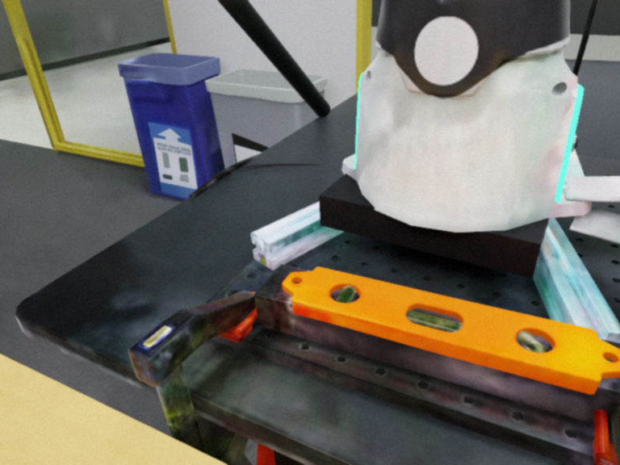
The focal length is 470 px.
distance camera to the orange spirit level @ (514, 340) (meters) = 0.246
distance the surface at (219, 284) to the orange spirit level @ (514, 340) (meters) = 0.226
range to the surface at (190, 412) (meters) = 0.287
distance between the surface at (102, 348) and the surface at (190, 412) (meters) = 0.084
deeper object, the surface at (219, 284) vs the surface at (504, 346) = surface at (219, 284)
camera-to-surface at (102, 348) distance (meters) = 0.323
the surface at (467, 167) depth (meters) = 0.286
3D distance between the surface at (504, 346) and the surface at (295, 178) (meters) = 0.358
